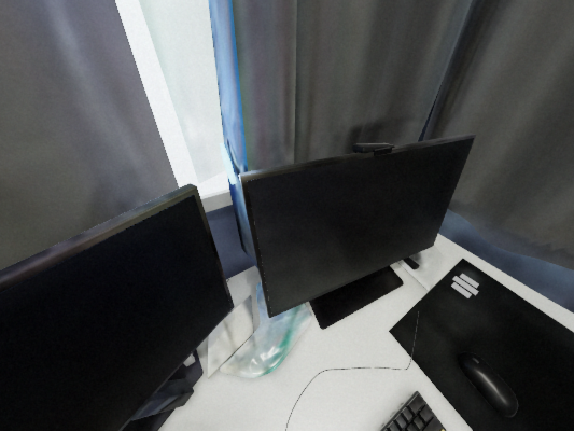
> between the monitor at (299, 221) and the paper at (226, 329) which is further from camera
A) the paper
B) the monitor
A) the paper
> What's the z-distance of the webcam at (375, 149) from the camera?
A) 6.3 centimeters
B) 11.3 centimeters
C) 36.9 centimeters
D) 20.4 centimeters
C) 36.9 centimeters
> From the camera, how far is the spot at (151, 249)?
A) 26.6 centimeters
B) 12.9 centimeters
A) 26.6 centimeters
> Does the camera see the spot at (140, 406) at a greater distance than the spot at (158, 286)?
A) No
B) Yes
B) Yes
> Which is closer to where the photo was taken from, the spot at (330, 218) or the spot at (243, 109)?
A) the spot at (243, 109)
B) the spot at (330, 218)
A) the spot at (243, 109)
